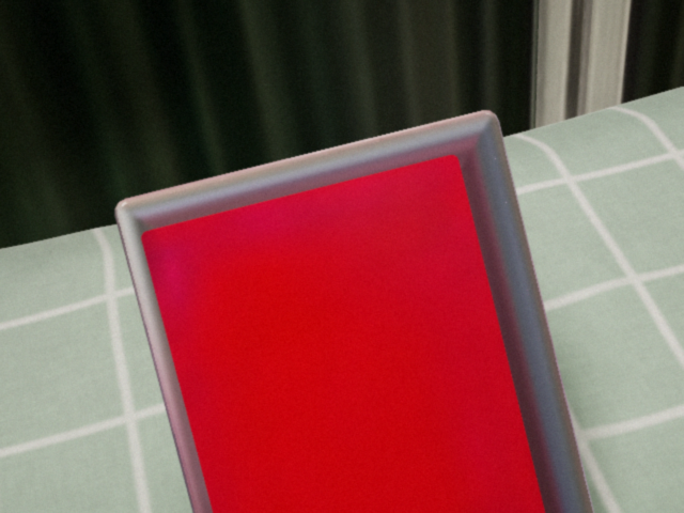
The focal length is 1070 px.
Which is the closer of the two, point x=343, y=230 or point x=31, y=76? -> point x=343, y=230
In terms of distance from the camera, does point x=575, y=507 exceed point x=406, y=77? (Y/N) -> N
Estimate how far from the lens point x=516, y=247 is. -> approx. 9.2 inches
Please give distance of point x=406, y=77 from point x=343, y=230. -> approx. 16.5 inches
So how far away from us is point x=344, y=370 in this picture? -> approx. 9.0 inches
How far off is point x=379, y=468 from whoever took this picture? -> approx. 9.1 inches
